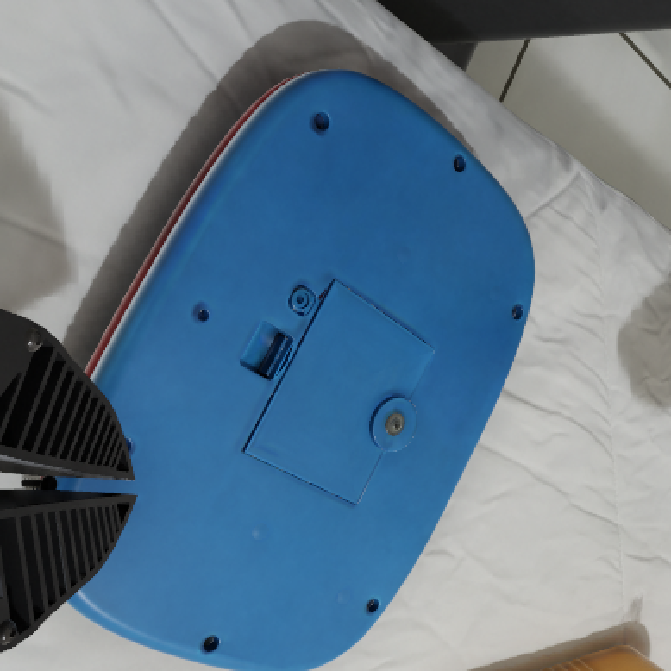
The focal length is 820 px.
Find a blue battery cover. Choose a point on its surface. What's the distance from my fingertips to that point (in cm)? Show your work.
Where the fingertips would meet: pixel (72, 484), depth: about 17.6 cm
Blue battery cover: pixel (361, 347), depth: about 24.8 cm
Forward = object depth - fingertip depth = 24.8 - 17.6 = 7.2 cm
Right of the fingertips: about 5.4 cm
Down from the fingertips: about -3.4 cm
Total distance = sqrt(forward^2 + right^2 + down^2) = sqrt(7.2^2 + 5.4^2 + (-3.4)^2) = 9.6 cm
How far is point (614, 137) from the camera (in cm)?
124.3
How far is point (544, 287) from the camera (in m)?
0.337
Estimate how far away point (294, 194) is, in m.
0.224
